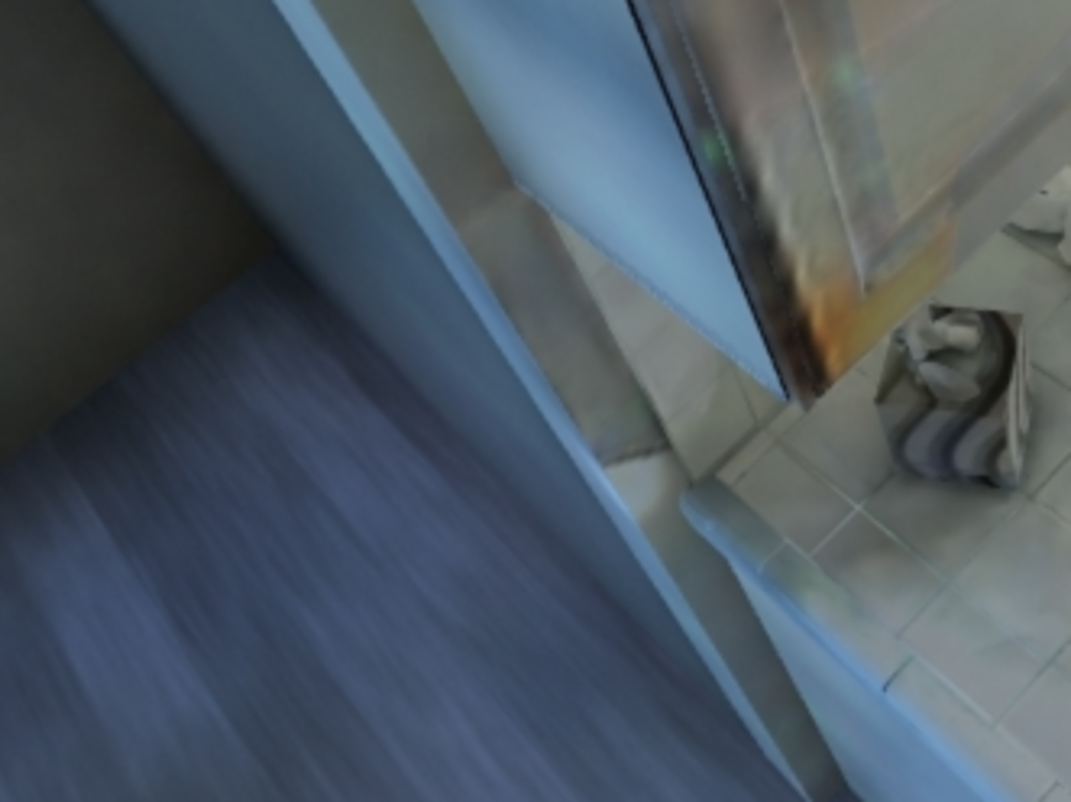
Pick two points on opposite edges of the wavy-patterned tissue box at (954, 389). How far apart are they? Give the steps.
Real size ~ 16.8 cm
Opposite edges: (942, 481), (966, 307)
Size in the image = sqrt((966 - 942)**2 + (481 - 307)**2) = 176 px
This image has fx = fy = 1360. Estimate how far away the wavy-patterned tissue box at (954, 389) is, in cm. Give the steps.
Depth = focal length * real size / size in the image = 1360 * 16.8 / 176 = 129.8 cm
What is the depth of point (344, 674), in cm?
235.0
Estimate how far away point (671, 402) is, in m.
1.247
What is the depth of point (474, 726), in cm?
222.9
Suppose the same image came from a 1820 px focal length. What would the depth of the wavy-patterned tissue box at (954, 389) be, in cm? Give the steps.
Depth = focal length * real size / size in the image = 1820 * 16.8 / 176 = 173.7 cm
